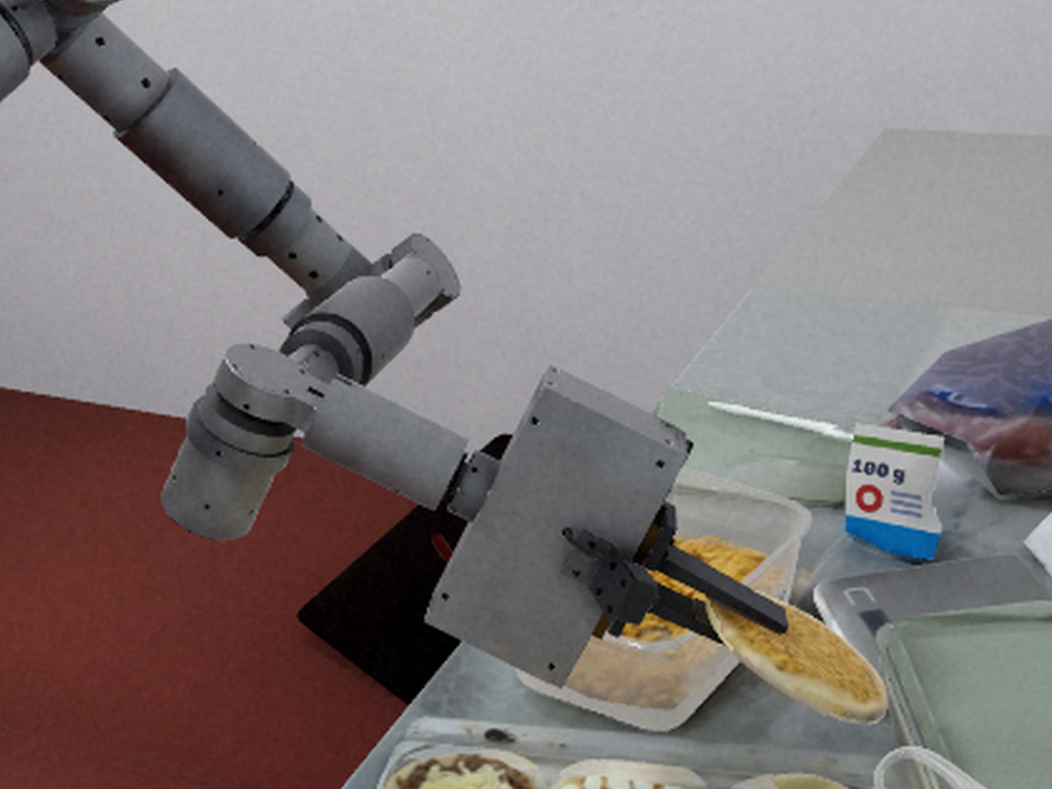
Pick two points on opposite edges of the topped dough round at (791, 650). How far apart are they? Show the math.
True size ≈ 9.6 cm
Endpoints: (727, 608), (885, 713)
Size in the image = √((885 − 727)² + (713 − 608)²) = 190 px
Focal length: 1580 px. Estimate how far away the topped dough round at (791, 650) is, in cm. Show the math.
Depth = focal length × true size / size in the image = 1580 × 9.6 / 190 = 79.8 cm
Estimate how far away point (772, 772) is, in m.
0.996
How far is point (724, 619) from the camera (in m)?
0.835
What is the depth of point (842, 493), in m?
1.289
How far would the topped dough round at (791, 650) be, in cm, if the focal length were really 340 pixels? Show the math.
Depth = focal length × true size / size in the image = 340 × 9.6 / 190 = 17.2 cm
